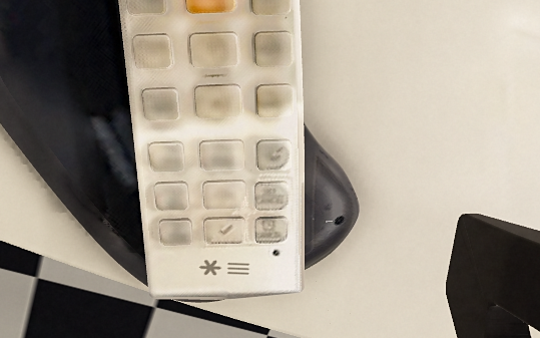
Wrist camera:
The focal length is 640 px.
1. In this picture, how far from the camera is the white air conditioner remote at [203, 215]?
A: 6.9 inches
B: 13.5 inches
A: 6.9 inches
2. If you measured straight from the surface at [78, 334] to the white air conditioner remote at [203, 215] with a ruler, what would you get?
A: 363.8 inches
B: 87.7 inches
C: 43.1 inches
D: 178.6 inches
C: 43.1 inches
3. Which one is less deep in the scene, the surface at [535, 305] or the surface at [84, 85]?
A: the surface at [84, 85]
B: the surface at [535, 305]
B: the surface at [535, 305]
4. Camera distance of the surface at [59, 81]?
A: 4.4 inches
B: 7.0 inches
B: 7.0 inches
